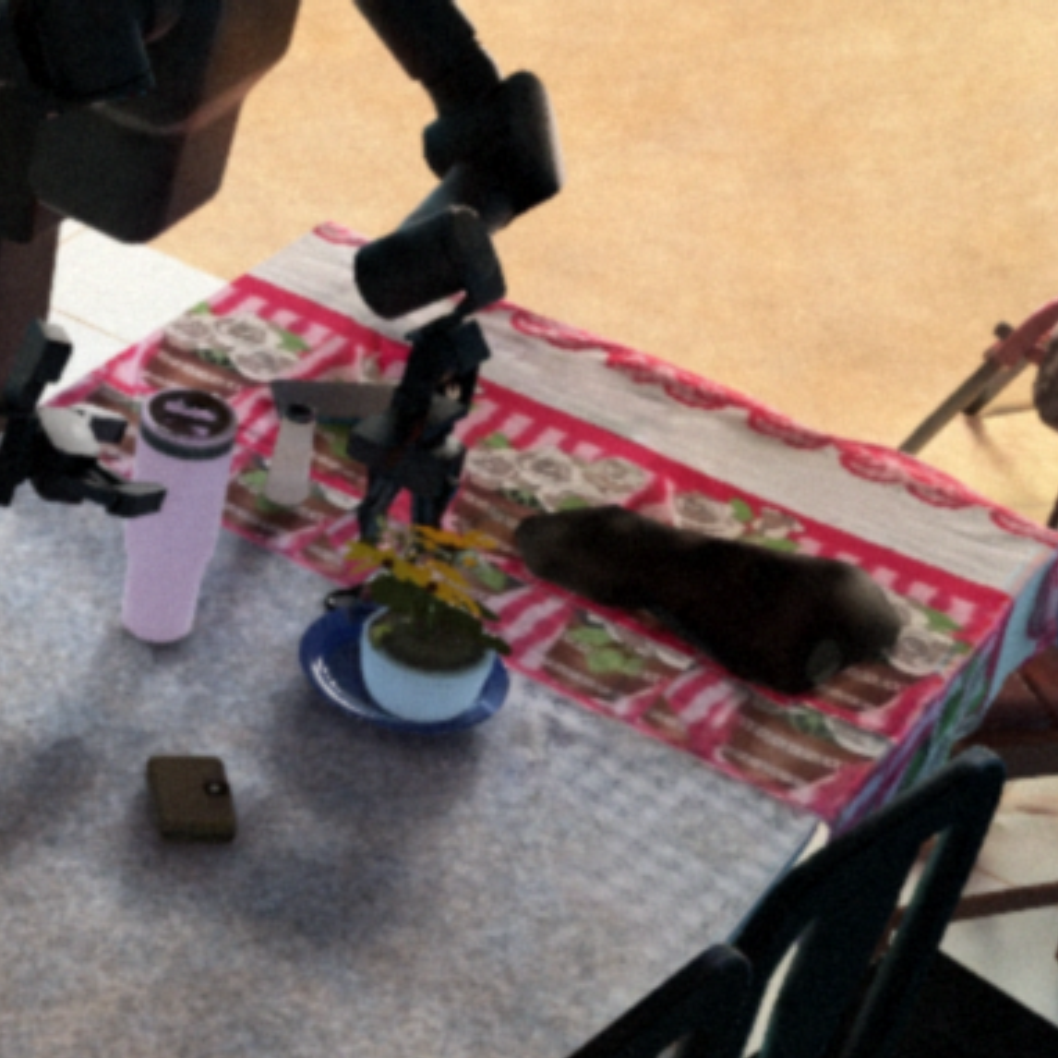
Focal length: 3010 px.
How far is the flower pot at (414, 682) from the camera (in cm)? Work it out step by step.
Physical size: about 11.9 cm
Opposite edges: (362, 625), (485, 606)
Apparent size = sqrt((485 - 362)^2 + (625 - 606)^2) = 124 px
Depth = focal length * physical size / apparent size = 3010 * 11.9 / 124 = 288.9 cm
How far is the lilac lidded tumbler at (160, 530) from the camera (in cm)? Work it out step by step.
Physical size: about 8.5 cm
Opposite edges: (125, 525), (215, 538)
Apparent size = sqrt((215 - 125)^2 + (538 - 525)^2) = 91 px
Depth = focal length * physical size / apparent size = 3010 * 8.5 / 91 = 281.2 cm
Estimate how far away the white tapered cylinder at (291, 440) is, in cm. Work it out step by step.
Physical size: about 10.9 cm
Opposite edges: (283, 506), (296, 401)
Apparent size = sqrt((296 - 283)^2 + (506 - 401)^2) = 106 px
Depth = focal length * physical size / apparent size = 3010 * 10.9 / 106 = 309.5 cm
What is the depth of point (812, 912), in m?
2.191
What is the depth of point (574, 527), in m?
3.107
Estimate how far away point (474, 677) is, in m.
2.760
